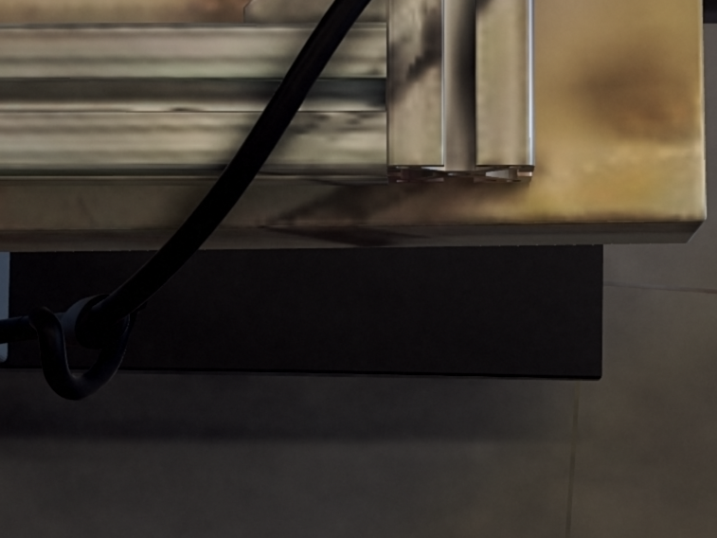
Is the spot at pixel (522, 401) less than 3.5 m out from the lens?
Yep
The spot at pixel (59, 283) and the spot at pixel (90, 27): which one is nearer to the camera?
The spot at pixel (90, 27)
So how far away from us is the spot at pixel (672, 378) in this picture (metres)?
Around 1.65 m
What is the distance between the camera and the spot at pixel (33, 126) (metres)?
Around 0.87 m
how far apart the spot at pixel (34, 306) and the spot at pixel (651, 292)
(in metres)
Around 0.30 m
